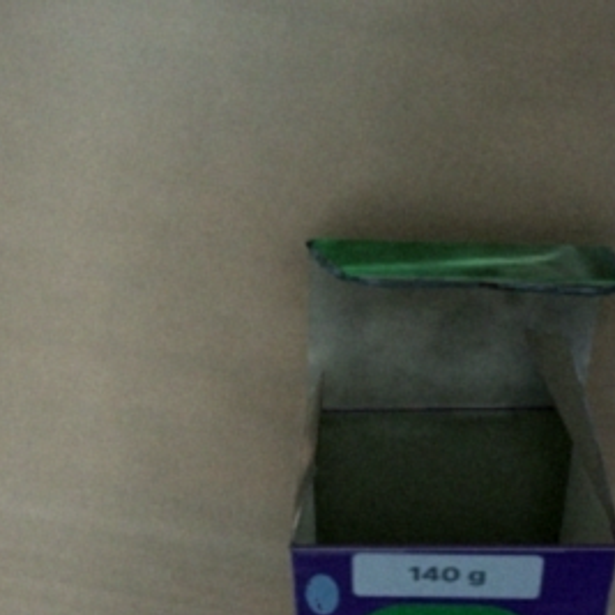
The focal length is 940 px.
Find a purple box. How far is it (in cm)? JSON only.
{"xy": [431, 524], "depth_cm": 20.9}
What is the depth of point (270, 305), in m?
0.181
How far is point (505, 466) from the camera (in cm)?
19.9
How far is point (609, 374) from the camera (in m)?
0.187
